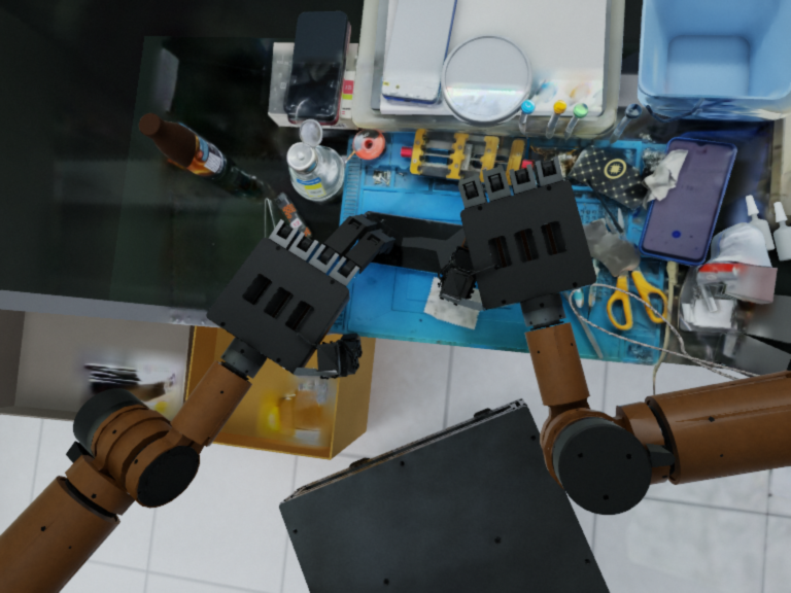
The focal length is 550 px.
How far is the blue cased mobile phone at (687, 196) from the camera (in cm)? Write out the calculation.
True size ≈ 16.2 cm
Endpoints: (670, 260), (703, 140)
Size in the image = √((703 - 670)² + (260 - 140)²) = 124 px
Distance from the camera = focal length · true size / size in the image = 550 · 16.2 / 124 = 71.9 cm
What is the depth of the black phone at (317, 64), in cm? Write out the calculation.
True size ≈ 7.4 cm
Endpoints: (291, 61), (341, 67)
Size in the image = √((341 - 291)² + (67 - 61)²) = 50 px
Distance from the camera = focal length · true size / size in the image = 550 · 7.4 / 50 = 81.4 cm
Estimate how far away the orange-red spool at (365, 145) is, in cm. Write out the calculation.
True size ≈ 5.0 cm
Endpoints: (352, 145), (387, 145)
Size in the image = 387 - 352 = 35 px
Distance from the camera = focal length · true size / size in the image = 550 · 5.0 / 35 = 78.6 cm
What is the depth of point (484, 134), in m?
0.765
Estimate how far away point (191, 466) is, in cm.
61.7
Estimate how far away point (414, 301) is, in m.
0.775
